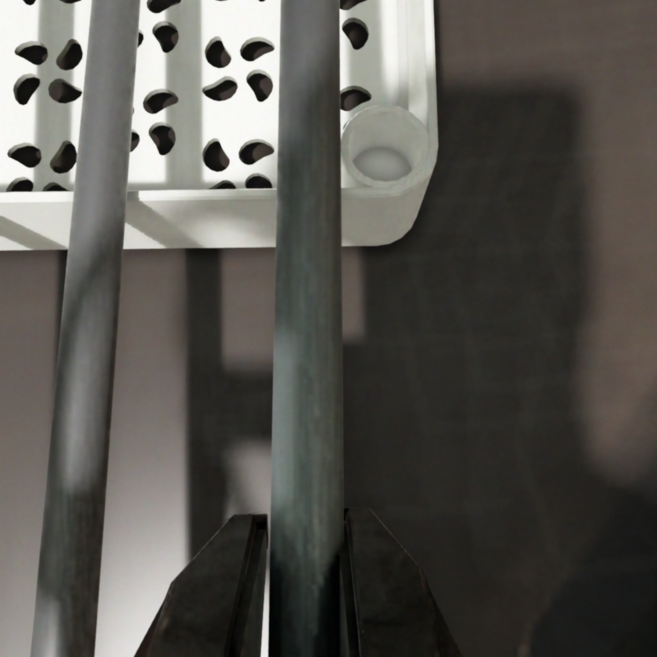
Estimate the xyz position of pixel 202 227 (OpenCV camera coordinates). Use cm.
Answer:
(-2.7, -2.1, 14.2)

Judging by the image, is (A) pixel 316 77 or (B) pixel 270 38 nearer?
(A) pixel 316 77

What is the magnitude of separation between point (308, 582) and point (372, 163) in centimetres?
9.3

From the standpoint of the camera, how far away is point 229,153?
16.0 centimetres

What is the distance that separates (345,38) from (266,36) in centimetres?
1.9

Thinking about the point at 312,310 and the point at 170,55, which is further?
the point at 170,55

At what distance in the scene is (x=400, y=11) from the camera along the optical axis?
0.17 meters

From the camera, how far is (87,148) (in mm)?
118

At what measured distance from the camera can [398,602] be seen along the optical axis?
0.218 ft

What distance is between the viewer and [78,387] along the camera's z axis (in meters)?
0.11

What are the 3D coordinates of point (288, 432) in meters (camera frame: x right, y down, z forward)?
(-0.005, 0.013, 0.082)

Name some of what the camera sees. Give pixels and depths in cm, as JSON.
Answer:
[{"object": "grey rod", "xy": [305, 62], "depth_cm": 9.5}]

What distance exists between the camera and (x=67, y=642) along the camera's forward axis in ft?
0.32

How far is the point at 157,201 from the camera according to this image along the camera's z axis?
127mm

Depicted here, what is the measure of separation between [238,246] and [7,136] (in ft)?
0.21

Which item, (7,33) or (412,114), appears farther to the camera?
(7,33)

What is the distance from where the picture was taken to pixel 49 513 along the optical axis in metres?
0.10
